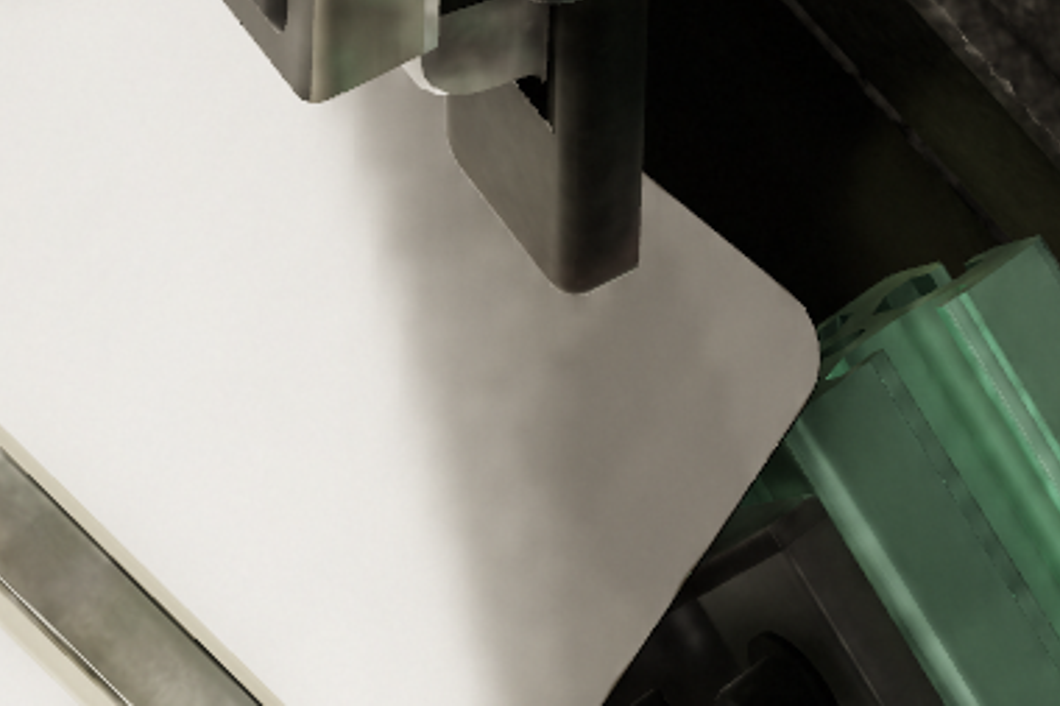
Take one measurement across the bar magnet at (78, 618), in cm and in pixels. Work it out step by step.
Actual span ≈ 1.4 cm
Endpoints: (36, 662), (136, 560)
Span in the image = √((136 - 36)² + (662 - 560)²) = 143 px
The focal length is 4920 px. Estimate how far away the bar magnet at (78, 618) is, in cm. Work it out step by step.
Distance = focal length · actual span / span in the image = 4920 · 1.4 / 143 = 48.2 cm
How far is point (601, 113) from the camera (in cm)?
38.4
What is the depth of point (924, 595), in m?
0.522
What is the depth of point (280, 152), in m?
0.493
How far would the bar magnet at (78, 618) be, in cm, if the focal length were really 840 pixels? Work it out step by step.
Distance = focal length · actual span / span in the image = 840 · 1.4 / 143 = 8.2 cm
